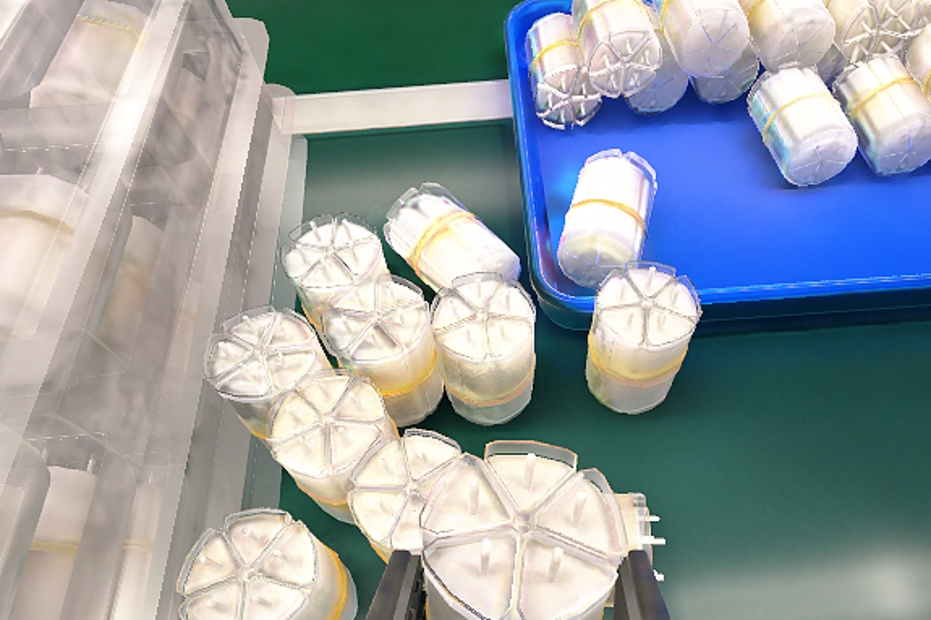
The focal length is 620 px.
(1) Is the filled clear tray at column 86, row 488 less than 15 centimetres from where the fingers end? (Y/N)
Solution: Y.
